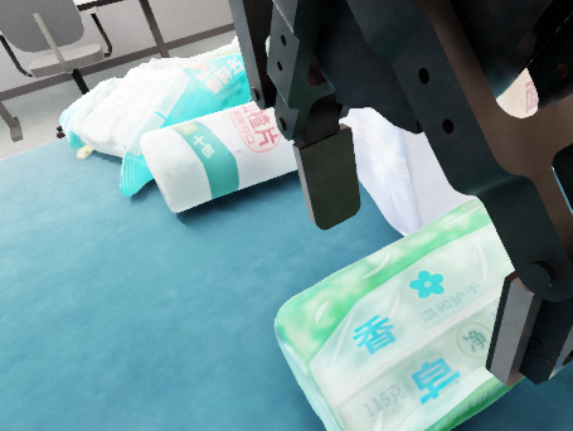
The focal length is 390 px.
Prompt: Tell me which of point [44, 202] and point [334, 3] sits nearer to the lens.
Response: point [334, 3]

Prompt: Tell me which of point [388, 255] and point [52, 183] sits nearer to the lens.
Response: point [388, 255]

Prompt: Tell me which of point [428, 90] and point [11, 367] sits nearer to the lens.
Response: point [428, 90]

Prompt: What is the distance between the camera and point [91, 132]?
Response: 43.8 cm

Prompt: dist point [428, 90] to point [388, 255]?
Response: 11.3 cm

Prompt: Estimate how far point [11, 367] lies from point [91, 132] in the physical scene.
Response: 27.3 cm

Prompt: What distance separates point [52, 183] from point [44, 202]?
Response: 4.1 cm

